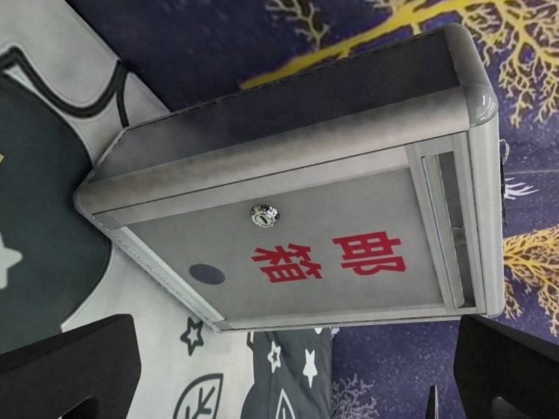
(1) What is the width of the silver metal mailbox?
[A] 10.8 inches [B] 16.8 inches
Solution: A
(2) Where along the depth axis is the silver metal mailbox, counting from the camera?
[A] 3.8 inches [B] 7.9 inches
Solution: B
